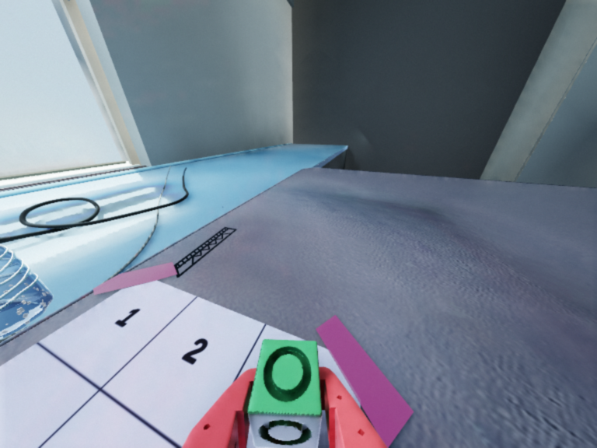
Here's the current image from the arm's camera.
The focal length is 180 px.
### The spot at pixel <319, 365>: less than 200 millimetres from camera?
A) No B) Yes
B) Yes

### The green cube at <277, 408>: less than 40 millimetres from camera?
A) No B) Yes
A) No

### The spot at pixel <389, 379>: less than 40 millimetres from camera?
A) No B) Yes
A) No

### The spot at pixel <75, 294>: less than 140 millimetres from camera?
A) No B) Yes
A) No

